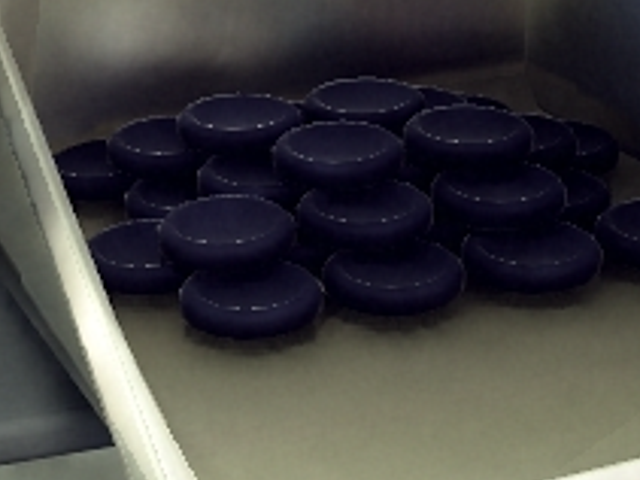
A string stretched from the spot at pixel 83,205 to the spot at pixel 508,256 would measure 0.055 m.
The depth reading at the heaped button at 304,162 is 0.196 m.
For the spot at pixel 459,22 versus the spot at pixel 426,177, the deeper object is the spot at pixel 459,22.
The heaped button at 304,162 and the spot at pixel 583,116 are 0.051 m apart.
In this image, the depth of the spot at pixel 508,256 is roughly 0.192 m.
